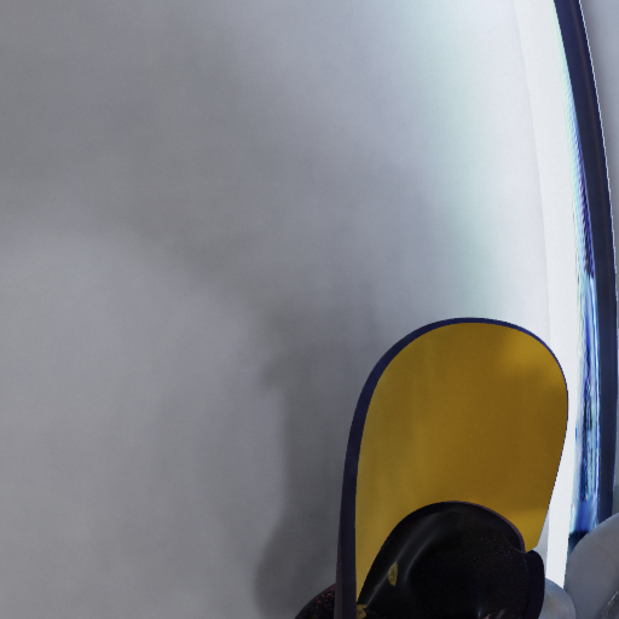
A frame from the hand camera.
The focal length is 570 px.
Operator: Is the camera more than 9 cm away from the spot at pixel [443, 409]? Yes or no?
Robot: yes
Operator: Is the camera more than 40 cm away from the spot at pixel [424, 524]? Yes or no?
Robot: no
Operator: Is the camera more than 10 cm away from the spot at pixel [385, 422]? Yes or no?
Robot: yes
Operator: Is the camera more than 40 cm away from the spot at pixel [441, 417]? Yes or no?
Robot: no
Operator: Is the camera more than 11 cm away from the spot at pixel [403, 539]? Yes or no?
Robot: yes
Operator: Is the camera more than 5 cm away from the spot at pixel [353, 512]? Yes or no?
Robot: yes
